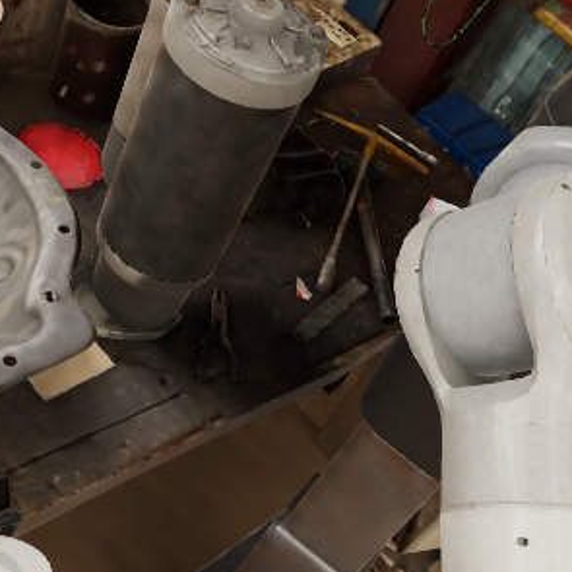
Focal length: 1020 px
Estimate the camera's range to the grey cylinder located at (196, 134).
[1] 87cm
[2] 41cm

[1] 87cm

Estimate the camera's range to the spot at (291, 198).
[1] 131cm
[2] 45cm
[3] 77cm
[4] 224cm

[1] 131cm

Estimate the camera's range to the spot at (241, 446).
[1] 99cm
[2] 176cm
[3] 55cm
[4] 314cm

[2] 176cm

